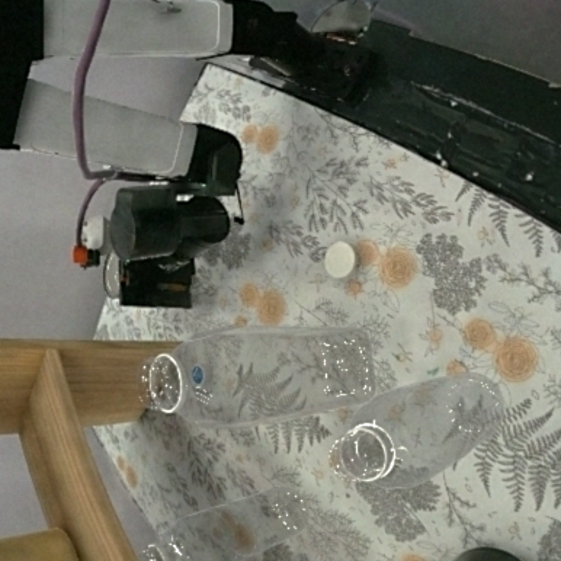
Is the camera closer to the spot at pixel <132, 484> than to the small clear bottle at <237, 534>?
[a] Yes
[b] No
b
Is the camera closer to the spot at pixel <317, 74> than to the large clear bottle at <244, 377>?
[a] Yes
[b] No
b
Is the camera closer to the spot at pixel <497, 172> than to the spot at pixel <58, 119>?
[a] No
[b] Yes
a
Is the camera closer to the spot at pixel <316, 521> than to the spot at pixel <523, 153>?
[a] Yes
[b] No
b
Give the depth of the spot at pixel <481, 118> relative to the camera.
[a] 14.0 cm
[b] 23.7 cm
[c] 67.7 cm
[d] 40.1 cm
d
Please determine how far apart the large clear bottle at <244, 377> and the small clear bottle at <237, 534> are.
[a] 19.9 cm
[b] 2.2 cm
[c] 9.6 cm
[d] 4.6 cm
a
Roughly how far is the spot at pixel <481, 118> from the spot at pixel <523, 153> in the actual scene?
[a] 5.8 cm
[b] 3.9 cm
a
